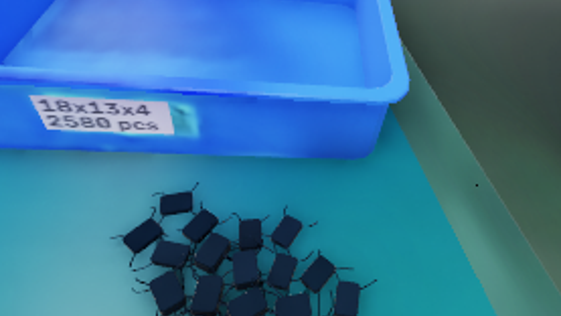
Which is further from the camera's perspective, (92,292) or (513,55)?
(513,55)

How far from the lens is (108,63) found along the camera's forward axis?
14.37 inches

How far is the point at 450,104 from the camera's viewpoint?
351mm

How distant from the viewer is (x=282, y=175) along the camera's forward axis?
0.30m

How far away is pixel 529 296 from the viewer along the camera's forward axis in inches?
9.75

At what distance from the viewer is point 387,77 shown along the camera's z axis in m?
0.28

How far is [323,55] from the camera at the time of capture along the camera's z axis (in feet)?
1.24

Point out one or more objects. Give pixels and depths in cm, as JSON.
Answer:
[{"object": "blue parts bin", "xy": [67, 5], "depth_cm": 41.4}]

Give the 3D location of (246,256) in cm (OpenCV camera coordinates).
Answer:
(-1.4, 5.1, 25.9)

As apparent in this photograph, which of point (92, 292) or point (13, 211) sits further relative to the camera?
point (13, 211)

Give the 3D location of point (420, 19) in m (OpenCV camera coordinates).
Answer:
(0.158, -0.155, 0.433)

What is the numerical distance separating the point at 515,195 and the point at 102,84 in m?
0.28

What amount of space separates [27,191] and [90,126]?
0.162 ft

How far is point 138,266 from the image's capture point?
267mm

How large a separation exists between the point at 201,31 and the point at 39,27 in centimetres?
12.7

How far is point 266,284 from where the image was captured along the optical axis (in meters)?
0.26

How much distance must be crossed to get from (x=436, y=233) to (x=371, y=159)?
0.230 ft

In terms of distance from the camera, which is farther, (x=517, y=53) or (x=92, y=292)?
(x=517, y=53)
